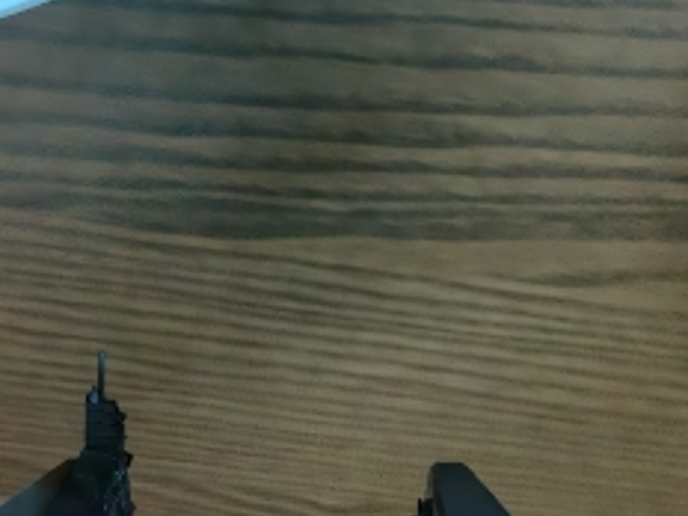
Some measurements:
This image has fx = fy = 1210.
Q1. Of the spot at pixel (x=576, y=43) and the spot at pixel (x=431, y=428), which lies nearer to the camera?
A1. The spot at pixel (x=576, y=43)

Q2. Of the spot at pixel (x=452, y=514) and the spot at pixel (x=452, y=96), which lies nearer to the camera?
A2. The spot at pixel (x=452, y=514)

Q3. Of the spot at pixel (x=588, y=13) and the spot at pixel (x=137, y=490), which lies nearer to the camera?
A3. The spot at pixel (x=588, y=13)

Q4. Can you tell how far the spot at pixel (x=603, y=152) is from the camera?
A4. 278 millimeters

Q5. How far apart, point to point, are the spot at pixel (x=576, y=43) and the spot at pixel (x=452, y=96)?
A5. 30 millimeters

